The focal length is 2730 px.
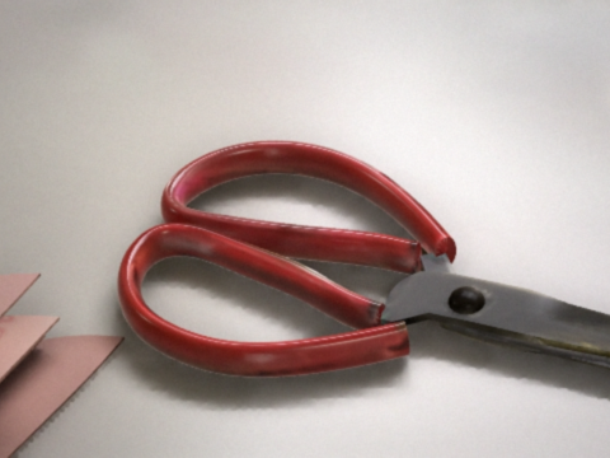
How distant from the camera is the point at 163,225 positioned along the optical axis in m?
0.887

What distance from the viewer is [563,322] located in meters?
0.845

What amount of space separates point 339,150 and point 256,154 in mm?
32

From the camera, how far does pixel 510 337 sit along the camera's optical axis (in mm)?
847

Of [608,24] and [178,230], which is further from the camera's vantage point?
[608,24]

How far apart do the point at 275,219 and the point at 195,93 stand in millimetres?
73

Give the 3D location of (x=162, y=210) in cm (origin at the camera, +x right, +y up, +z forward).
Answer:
(-4.7, 0.6, 89.8)

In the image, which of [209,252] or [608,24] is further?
[608,24]

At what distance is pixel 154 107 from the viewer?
952 mm

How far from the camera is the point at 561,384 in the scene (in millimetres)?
841

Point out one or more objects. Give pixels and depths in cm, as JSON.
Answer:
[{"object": "red handled scissors", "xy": [425, 290], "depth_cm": 86.0}]

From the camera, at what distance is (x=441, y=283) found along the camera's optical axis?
2.829 ft

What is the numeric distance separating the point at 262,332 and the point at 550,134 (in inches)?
5.11

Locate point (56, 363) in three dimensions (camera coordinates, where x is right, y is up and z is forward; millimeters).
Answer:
(-78, -42, 862)

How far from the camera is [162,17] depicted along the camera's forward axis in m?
0.988

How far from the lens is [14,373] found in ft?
2.822

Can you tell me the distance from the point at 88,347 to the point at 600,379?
162 mm

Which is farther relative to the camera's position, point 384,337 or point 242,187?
point 242,187
